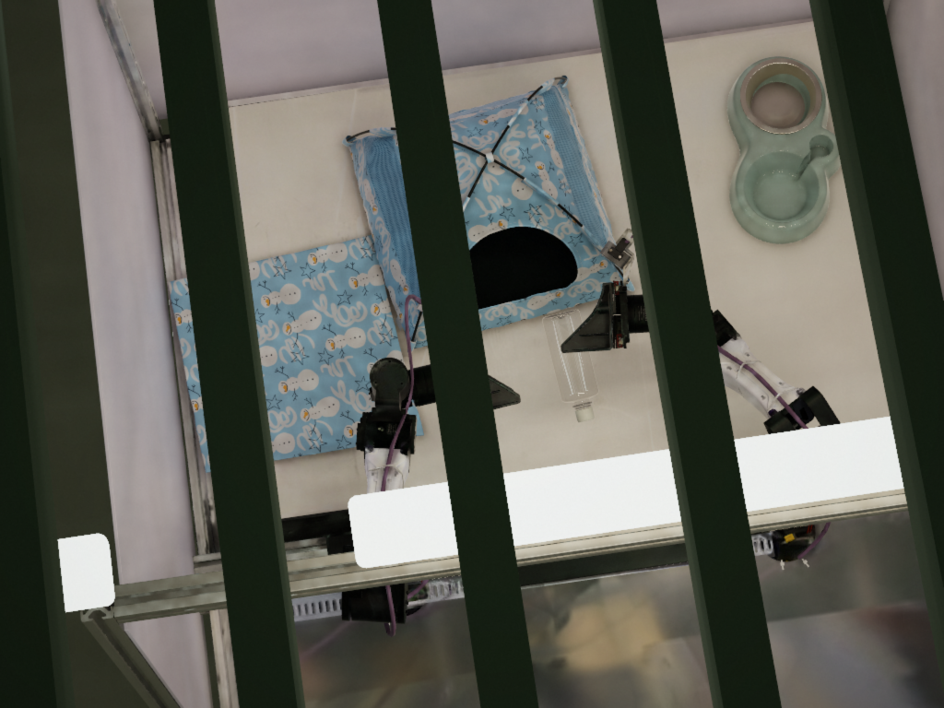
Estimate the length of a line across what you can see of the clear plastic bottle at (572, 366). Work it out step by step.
Physical span: about 14.8 cm
Edges: (560, 313), (583, 409)
Apparent span = sqrt((583 - 560)^2 + (409 - 313)^2) = 99 px
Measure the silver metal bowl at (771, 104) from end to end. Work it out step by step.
Physical span: about 13.2 cm
Edges: (740, 96), (822, 96)
Apparent span = 822 - 740 = 82 px
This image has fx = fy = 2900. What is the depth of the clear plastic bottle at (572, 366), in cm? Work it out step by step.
Distance = focal length * physical span / apparent span = 2900 * 14.8 / 99 = 433.5 cm
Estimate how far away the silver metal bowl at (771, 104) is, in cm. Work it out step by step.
Distance = focal length * physical span / apparent span = 2900 * 13.2 / 82 = 466.8 cm
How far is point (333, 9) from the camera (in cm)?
452.9
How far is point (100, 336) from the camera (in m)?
3.744
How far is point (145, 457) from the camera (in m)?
4.082
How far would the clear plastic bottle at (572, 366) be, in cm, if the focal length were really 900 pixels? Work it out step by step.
Distance = focal length * physical span / apparent span = 900 * 14.8 / 99 = 134.5 cm
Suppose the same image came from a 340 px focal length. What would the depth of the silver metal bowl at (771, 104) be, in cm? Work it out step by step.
Distance = focal length * physical span / apparent span = 340 * 13.2 / 82 = 54.7 cm
